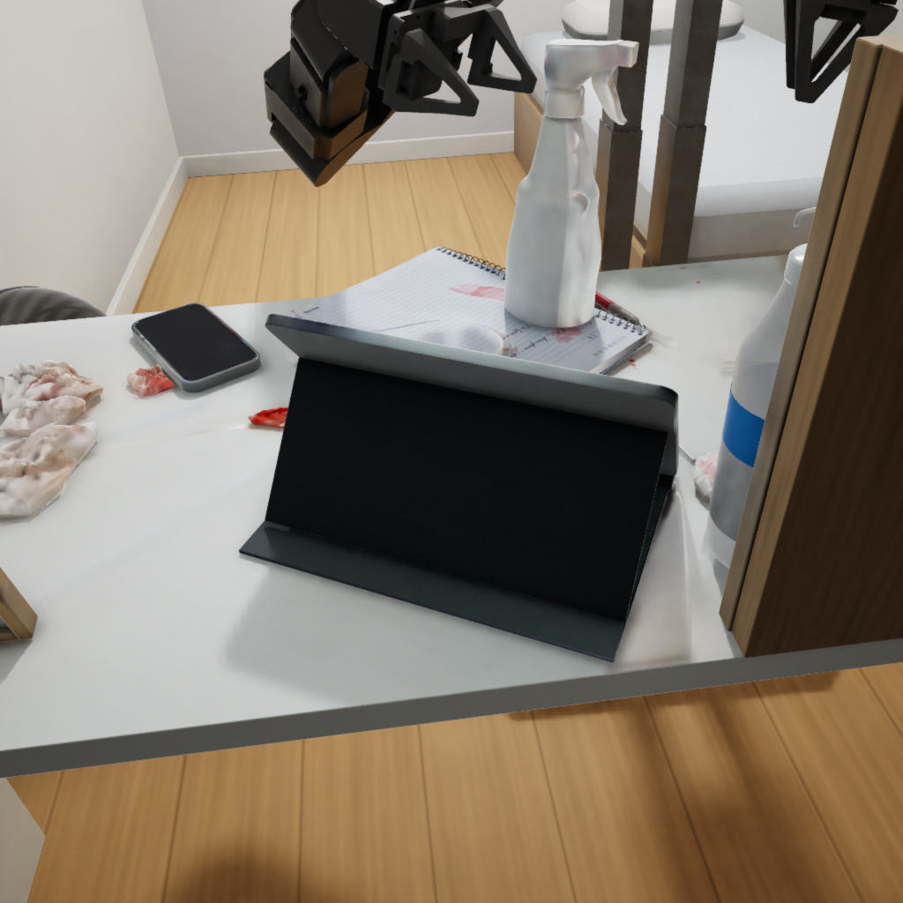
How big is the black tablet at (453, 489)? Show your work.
Actual size ≈ 25.9 cm
Endpoints: (277, 457), (655, 527)
Apparent size = √((655 − 277)² + (527 − 457)²) = 384 px
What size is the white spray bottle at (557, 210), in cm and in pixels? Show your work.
Actual size ≈ 18.0 cm
Endpoints: (546, 327), (567, 119)
Apparent size = √((567 − 546)² + (327 − 119)²) = 209 px
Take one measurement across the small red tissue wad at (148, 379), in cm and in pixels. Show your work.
Actual size ≈ 2.9 cm
Endpoints: (132, 387), (163, 374)
Apparent size = √((163 − 132)² + (387 − 374)²) = 34 px
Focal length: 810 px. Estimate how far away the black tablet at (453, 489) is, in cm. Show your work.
Distance from the camera = focal length × actual size ÷ apparent size = 810 × 25.9 ÷ 384 = 54.6 cm
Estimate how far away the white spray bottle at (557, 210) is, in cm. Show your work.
Distance from the camera = focal length × actual size ÷ apparent size = 810 × 18.0 ÷ 209 = 69.8 cm
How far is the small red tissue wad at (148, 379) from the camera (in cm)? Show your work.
Distance from the camera = focal length × actual size ÷ apparent size = 810 × 2.9 ÷ 34 = 69.1 cm
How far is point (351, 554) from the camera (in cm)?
54.5
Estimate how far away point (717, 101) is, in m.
2.391
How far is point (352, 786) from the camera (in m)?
1.254
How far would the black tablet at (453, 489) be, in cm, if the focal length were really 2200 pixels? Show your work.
Distance from the camera = focal length × actual size ÷ apparent size = 2200 × 25.9 ÷ 384 = 148.4 cm
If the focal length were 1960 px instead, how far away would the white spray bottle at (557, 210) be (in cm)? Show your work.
Distance from the camera = focal length × actual size ÷ apparent size = 1960 × 18.0 ÷ 209 = 168.8 cm
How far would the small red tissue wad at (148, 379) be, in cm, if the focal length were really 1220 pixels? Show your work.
Distance from the camera = focal length × actual size ÷ apparent size = 1220 × 2.9 ÷ 34 = 104.1 cm
